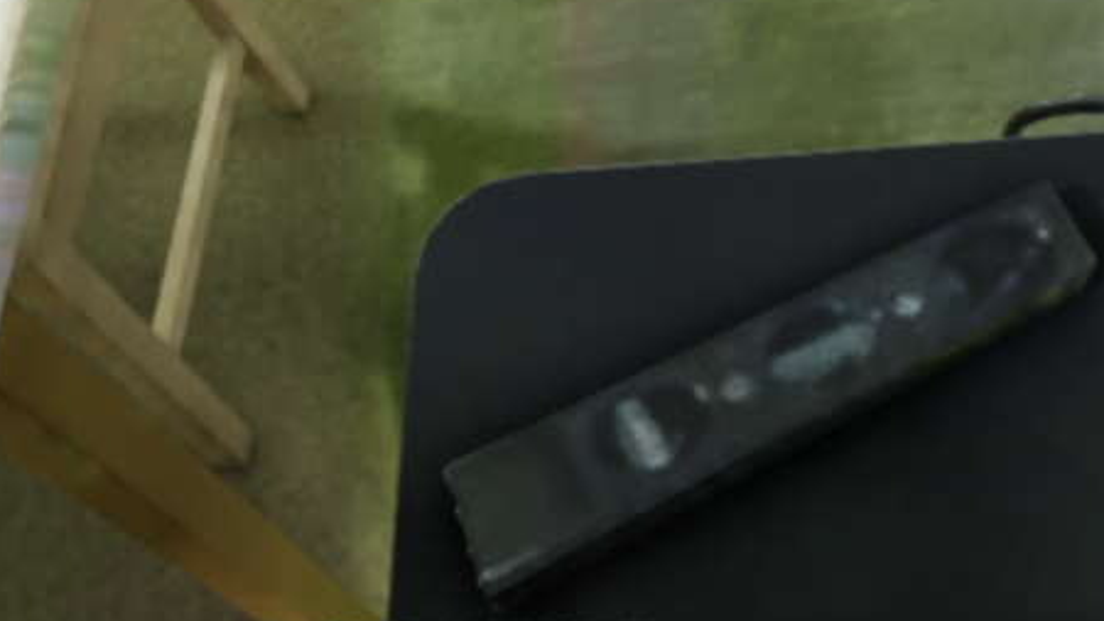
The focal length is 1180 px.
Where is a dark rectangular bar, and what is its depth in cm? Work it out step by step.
Pixel: (653, 450)
Edges: (466, 543), (1066, 212)
Span in the image = √((1066 − 466)² + (543 − 212)²) = 685 px
Physical span ≈ 17.8 cm
Distance from the camera = focal length × physical span ÷ span in the image = 1180 × 17.8 ÷ 685 = 30.7 cm
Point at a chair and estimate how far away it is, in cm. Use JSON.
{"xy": [82, 94], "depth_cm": 90.1}
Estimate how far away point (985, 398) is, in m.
0.306
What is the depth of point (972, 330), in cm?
29.9
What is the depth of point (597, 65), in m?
1.288
